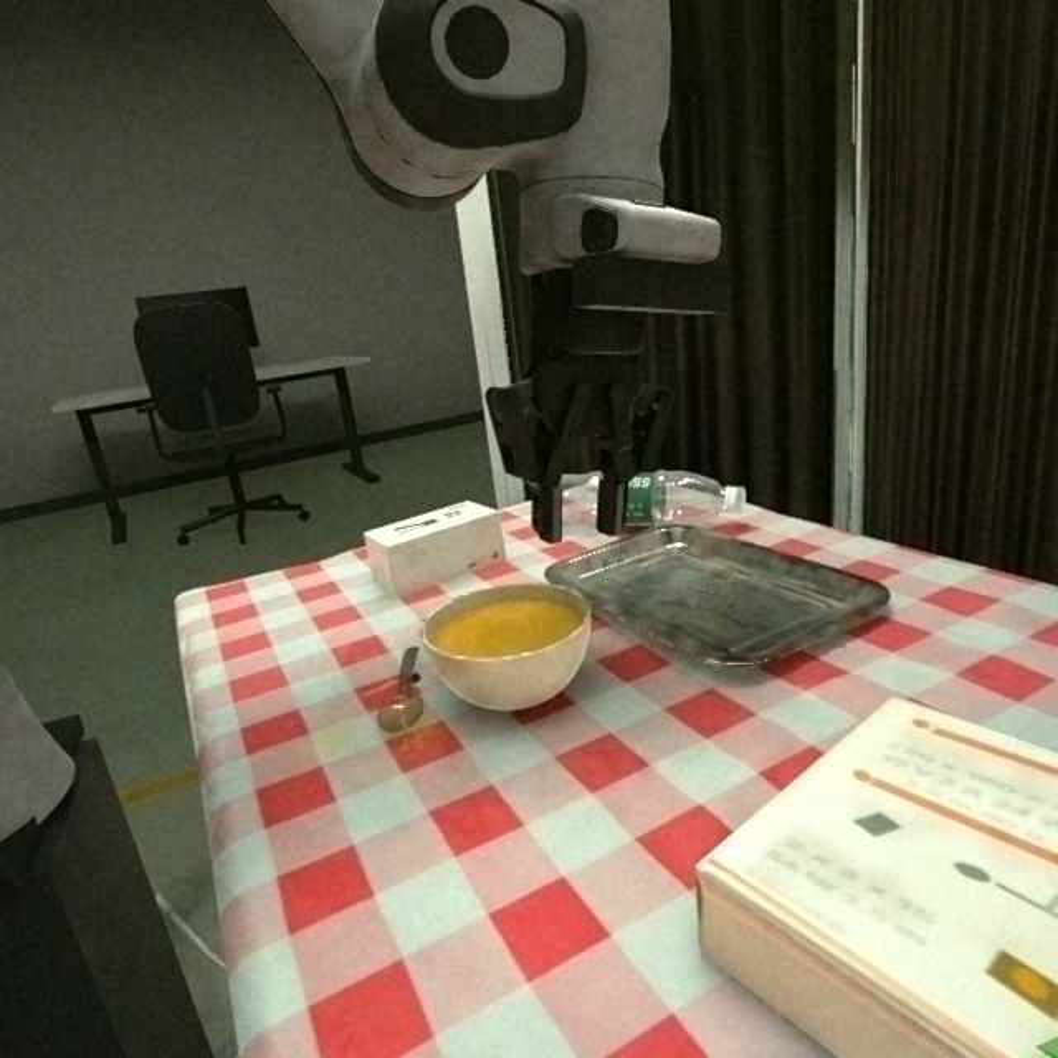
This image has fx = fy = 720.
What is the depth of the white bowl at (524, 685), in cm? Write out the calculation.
True size ≈ 10.4 cm
Edge pixels: (431, 666), (590, 626)
Size in the image = sqrt((590 - 431)^2 + (666 - 626)^2) = 164 px
Distance from the camera = focal length * true size / size in the image = 720 * 10.4 / 164 = 45.7 cm
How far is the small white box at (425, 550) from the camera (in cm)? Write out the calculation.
True size ≈ 13.6 cm
Edge pixels: (370, 568), (500, 528)
Size in the image = sqrt((500 - 370)^2 + (568 - 528)^2) = 136 px
Distance from the camera = focal length * true size / size in the image = 720 * 13.6 / 136 = 72.0 cm
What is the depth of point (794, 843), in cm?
28.3
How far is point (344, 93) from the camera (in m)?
0.45
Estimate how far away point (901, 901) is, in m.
0.25
